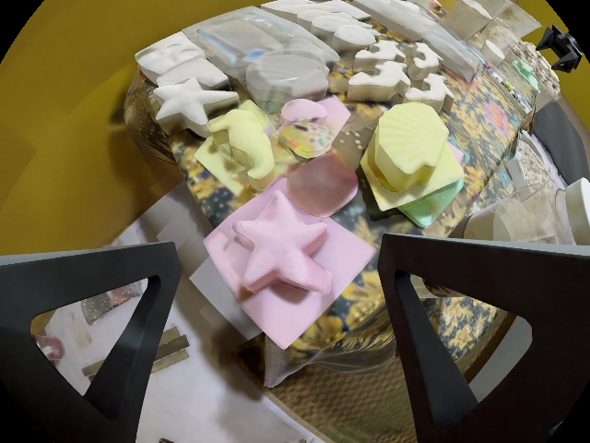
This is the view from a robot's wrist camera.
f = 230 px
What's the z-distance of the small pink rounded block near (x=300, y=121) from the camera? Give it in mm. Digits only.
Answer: 154
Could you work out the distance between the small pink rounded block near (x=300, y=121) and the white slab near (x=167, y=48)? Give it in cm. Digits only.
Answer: 18.7
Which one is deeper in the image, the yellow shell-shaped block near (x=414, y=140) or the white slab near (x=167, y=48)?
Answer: white slab
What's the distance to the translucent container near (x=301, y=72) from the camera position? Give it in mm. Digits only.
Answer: 154
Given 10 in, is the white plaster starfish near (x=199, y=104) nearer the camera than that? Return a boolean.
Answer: true
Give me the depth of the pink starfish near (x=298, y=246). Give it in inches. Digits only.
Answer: 4.8
